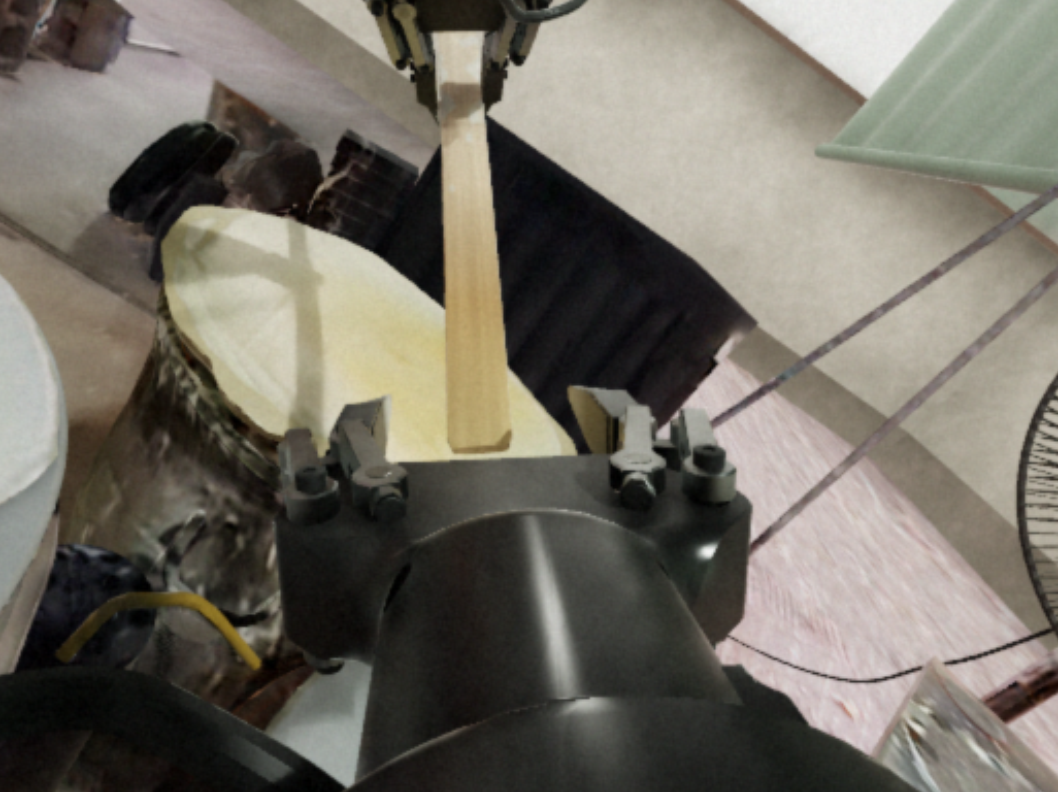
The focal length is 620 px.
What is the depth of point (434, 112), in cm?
38.0
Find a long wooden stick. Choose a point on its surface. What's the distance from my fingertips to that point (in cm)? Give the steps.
Where the fingertips would meet: pixel (480, 395), depth ≈ 23.5 cm
Long wooden stick: pixel (460, 112), depth ≈ 36.3 cm
Ahead = object depth - fingertip depth = 36.3 - 23.5 = 12.8 cm
Right of the fingertips ≈ -0.7 cm
Down from the fingertips ≈ -15.7 cm
Total distance = sqrt(ahead^2 + right^2 + down^2) = sqrt(12.8^2 + (-0.7)^2 + (-15.7)^2) = 20.3 cm
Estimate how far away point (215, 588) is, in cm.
45.9
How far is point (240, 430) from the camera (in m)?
0.440
